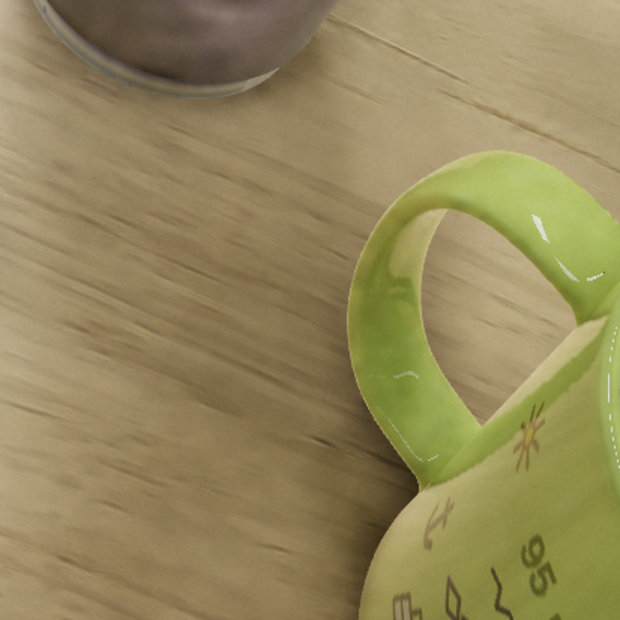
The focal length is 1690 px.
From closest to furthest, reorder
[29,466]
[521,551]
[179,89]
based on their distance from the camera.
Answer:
[521,551], [29,466], [179,89]

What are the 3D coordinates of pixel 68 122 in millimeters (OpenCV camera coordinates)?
(-47, -37, 333)

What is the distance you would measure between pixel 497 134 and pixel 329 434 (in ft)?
0.291

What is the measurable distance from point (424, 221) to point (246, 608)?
7.5 cm

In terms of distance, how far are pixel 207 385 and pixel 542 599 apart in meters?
0.097

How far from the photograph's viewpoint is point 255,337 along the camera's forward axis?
1.063 feet

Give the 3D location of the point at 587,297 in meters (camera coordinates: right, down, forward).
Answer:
(0.041, -0.002, 0.252)

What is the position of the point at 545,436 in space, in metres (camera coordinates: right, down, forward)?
(0.033, 0.018, 0.239)

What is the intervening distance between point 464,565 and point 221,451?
6.6 centimetres

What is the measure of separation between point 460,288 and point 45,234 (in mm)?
85

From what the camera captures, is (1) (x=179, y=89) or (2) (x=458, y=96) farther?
(2) (x=458, y=96)

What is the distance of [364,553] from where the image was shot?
12.18 inches

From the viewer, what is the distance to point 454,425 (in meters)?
0.307

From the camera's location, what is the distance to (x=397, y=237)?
279 millimetres

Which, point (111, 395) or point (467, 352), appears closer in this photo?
point (111, 395)

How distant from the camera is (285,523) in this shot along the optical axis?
30.7 cm

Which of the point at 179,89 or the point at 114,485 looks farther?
the point at 179,89

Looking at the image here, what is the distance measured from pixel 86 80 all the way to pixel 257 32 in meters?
0.039

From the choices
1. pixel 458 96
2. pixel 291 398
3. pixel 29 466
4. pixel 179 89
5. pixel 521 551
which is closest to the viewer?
pixel 521 551

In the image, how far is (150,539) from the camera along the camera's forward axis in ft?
0.973

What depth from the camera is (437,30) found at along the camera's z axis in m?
0.379

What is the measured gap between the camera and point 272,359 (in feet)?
1.059

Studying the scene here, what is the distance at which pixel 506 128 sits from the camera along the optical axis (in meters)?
0.372
